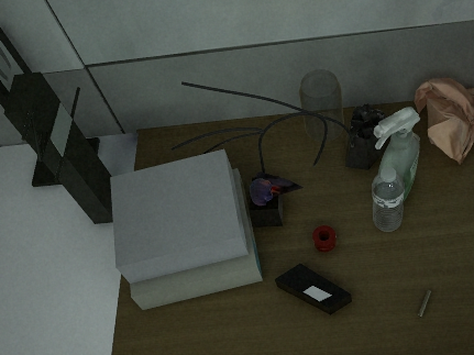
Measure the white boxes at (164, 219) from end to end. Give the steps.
Real size ~ 25.2 cm
Edge pixels: (113, 232), (238, 201)
Apparent size = sqrt((238 - 113)**2 + (232 - 201)**2) = 129 px
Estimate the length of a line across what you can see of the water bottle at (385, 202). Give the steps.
Real size ~ 5.6 cm
Edge pixels: (373, 202), (402, 202)
Apparent size = 402 - 373 = 29 px
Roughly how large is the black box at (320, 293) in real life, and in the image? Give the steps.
Real size ~ 13.4 cm
Edge pixels: (284, 272), (343, 307)
Apparent size = sqrt((343 - 284)**2 + (307 - 272)**2) = 69 px
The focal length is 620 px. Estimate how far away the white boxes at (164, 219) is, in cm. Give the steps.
Depth = focal length * real size / apparent size = 620 * 25.2 / 129 = 121.1 cm
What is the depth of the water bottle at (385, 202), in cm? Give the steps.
Depth = focal length * real size / apparent size = 620 * 5.6 / 29 = 119.7 cm
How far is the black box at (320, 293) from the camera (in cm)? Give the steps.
Depth = focal length * real size / apparent size = 620 * 13.4 / 69 = 120.4 cm
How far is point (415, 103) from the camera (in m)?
1.415
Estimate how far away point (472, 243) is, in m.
1.263
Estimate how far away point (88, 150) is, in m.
1.295
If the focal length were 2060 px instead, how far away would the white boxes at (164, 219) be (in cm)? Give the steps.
Depth = focal length * real size / apparent size = 2060 * 25.2 / 129 = 402.4 cm
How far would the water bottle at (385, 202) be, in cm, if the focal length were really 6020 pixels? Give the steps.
Depth = focal length * real size / apparent size = 6020 * 5.6 / 29 = 1162.5 cm
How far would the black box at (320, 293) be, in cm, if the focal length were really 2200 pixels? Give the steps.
Depth = focal length * real size / apparent size = 2200 * 13.4 / 69 = 427.2 cm
